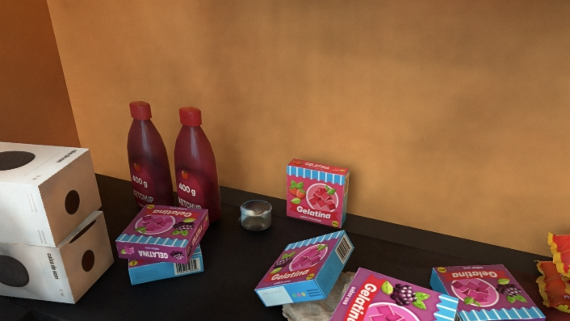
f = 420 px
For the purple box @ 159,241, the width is 0.10 m.
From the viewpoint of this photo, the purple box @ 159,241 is 0.51 m away.
